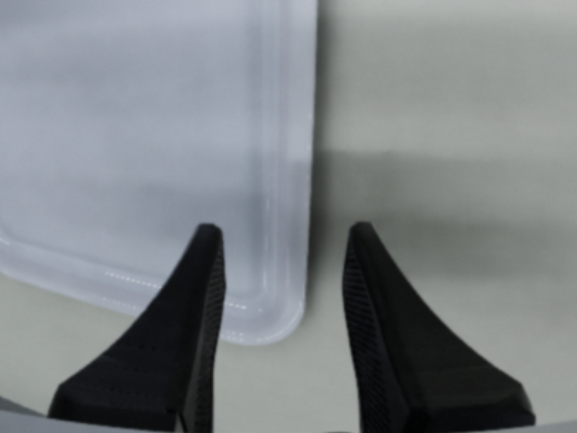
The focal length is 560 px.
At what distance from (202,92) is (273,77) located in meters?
0.03

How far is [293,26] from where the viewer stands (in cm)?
16.8

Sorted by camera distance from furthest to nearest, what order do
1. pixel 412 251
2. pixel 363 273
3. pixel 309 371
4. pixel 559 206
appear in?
pixel 309 371 > pixel 412 251 > pixel 559 206 > pixel 363 273

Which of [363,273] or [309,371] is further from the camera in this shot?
[309,371]

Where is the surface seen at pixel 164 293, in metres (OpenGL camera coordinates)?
(-0.027, -0.017, -0.119)

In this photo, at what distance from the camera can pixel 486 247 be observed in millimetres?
204

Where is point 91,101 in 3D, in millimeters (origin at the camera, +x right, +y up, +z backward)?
(-81, 46, -216)

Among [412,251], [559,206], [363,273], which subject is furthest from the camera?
[412,251]

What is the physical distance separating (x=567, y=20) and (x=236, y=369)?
22.1 cm

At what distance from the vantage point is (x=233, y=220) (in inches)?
8.95

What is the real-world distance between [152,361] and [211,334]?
0.126ft

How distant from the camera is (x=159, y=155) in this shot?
0.724ft

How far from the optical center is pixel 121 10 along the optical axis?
19.1cm

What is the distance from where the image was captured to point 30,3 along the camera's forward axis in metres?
0.20

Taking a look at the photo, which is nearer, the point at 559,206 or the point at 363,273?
the point at 363,273

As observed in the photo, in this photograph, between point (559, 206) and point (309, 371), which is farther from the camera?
point (309, 371)

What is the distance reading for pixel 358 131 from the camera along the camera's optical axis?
0.19 m

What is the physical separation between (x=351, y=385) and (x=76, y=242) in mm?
152

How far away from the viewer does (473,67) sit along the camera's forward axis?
171 mm

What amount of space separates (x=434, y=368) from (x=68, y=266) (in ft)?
0.73

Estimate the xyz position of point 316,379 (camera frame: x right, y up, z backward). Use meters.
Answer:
(0.014, -0.081, -0.269)

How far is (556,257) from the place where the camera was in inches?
7.80

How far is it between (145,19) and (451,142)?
118 mm
